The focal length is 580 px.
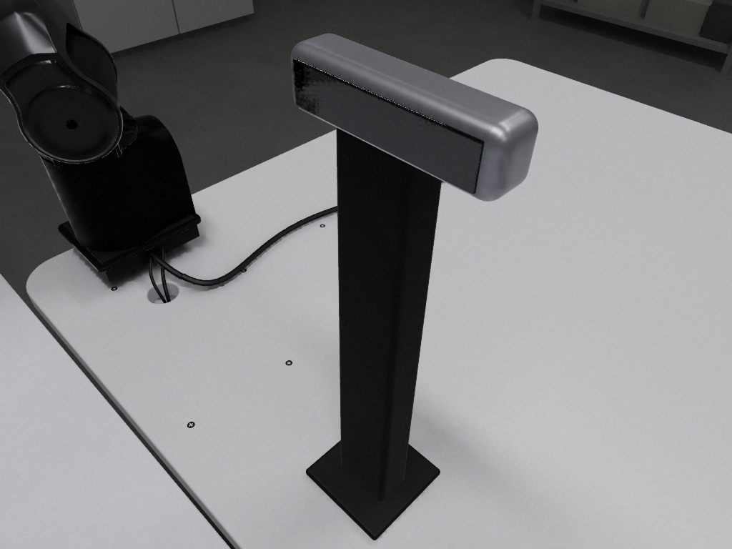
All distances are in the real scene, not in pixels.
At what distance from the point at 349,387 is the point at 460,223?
29.8 cm

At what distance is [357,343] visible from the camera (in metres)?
0.270

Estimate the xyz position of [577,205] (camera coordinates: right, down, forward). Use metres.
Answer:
(0.214, -0.070, 0.584)

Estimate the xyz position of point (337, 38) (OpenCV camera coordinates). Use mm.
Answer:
(-10, -81, 198)

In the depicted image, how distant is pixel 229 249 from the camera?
20.49 inches

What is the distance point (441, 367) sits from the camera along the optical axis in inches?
16.71

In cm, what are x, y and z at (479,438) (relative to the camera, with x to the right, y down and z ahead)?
(7.5, 10.8, 38.0)

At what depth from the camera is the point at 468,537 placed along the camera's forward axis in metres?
0.332

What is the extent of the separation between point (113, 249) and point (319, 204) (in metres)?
0.198

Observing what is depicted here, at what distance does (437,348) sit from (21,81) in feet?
1.075

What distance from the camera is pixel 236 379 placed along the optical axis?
0.412 meters

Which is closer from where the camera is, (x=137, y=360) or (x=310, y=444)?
(x=310, y=444)

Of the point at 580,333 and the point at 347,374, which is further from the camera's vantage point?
the point at 580,333

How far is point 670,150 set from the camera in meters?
0.671

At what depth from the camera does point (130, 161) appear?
0.433 m

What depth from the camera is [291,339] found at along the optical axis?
0.442m

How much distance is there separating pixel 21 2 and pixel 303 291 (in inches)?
10.71

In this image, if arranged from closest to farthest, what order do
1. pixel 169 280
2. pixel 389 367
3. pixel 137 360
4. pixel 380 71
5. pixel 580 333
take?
pixel 380 71
pixel 389 367
pixel 137 360
pixel 580 333
pixel 169 280

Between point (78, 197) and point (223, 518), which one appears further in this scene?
point (78, 197)

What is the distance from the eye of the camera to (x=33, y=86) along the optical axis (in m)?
0.357

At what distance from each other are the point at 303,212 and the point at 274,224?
0.107 feet

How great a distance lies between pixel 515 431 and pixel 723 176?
43.6 cm

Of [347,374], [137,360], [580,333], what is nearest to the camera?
[347,374]
